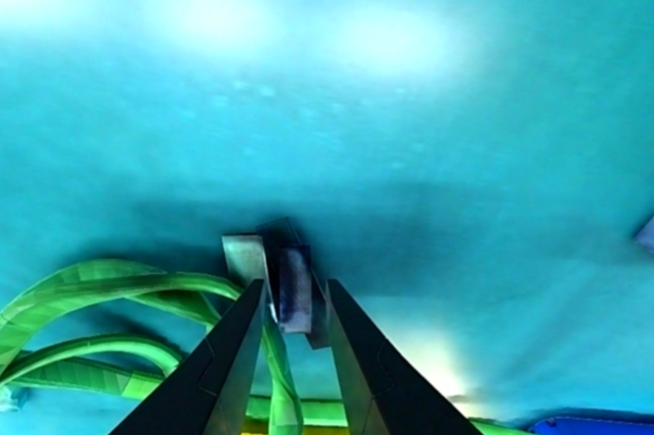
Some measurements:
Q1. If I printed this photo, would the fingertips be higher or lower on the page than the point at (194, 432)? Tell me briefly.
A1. The fingertips are higher in the photo.

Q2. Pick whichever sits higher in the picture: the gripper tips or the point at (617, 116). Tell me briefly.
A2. In the picture, the point at (617, 116) appears higher than the gripper tips.

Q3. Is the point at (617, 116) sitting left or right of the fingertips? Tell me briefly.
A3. The point at (617, 116) is positioned to the gripper's right.

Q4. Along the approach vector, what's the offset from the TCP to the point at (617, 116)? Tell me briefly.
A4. The approach depth from the fingertips to the point at (617, 116) is about 0.021 metres.

